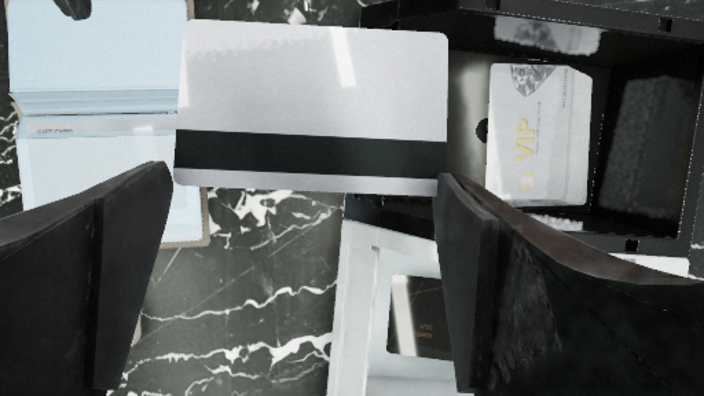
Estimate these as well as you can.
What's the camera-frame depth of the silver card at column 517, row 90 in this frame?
Around 12.0 in.
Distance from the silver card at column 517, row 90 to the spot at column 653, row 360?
Around 10.6 in.
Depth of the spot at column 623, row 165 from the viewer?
Around 11.7 in.
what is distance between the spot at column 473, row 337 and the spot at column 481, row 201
Around 1.3 in.
